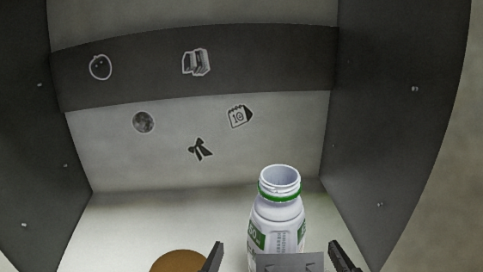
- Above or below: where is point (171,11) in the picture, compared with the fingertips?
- In the picture, point (171,11) is above the fingertips.
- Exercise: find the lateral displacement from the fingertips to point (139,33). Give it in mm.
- 199mm to the left, more or less.
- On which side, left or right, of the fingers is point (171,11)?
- Left.
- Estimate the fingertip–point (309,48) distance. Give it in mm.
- 304mm away.
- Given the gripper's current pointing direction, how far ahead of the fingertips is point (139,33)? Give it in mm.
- About 124mm along the axis.
